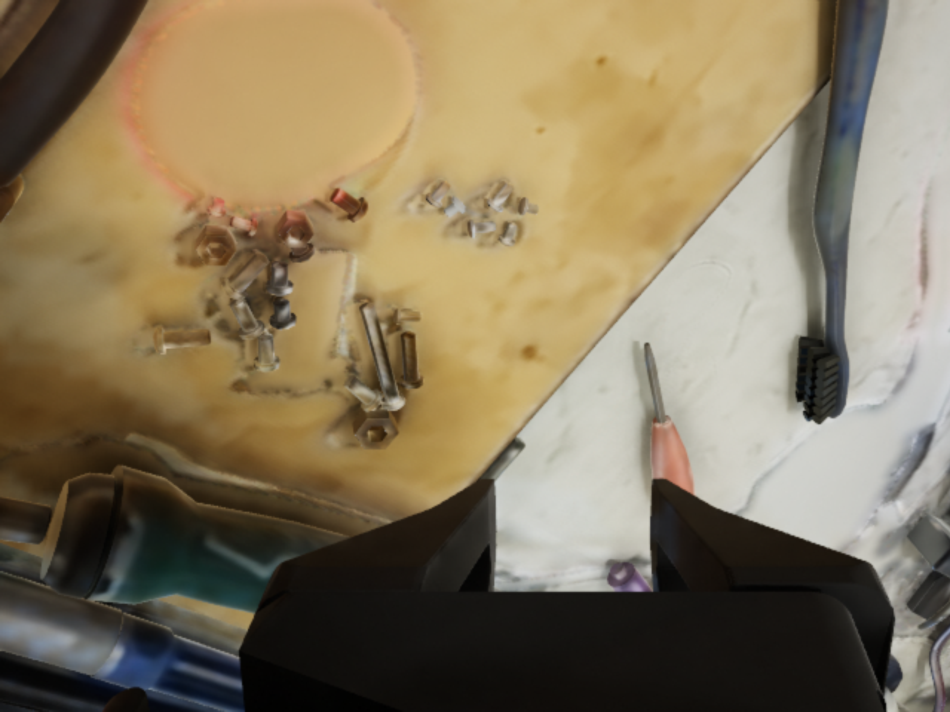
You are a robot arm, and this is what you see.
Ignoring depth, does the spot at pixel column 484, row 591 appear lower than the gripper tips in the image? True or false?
True
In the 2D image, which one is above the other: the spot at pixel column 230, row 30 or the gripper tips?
The spot at pixel column 230, row 30
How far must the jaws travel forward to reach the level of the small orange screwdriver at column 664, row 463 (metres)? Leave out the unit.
0.103
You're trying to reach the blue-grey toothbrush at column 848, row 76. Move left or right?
right
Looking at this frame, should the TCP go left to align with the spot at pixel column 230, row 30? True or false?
True
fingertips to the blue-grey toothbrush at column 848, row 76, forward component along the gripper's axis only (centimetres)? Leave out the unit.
8.7
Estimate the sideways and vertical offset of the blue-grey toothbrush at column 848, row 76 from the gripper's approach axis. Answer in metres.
0.067 right and 0.070 up
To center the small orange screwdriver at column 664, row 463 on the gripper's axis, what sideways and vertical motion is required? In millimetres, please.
28 right and 47 down
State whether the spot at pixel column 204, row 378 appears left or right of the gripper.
left
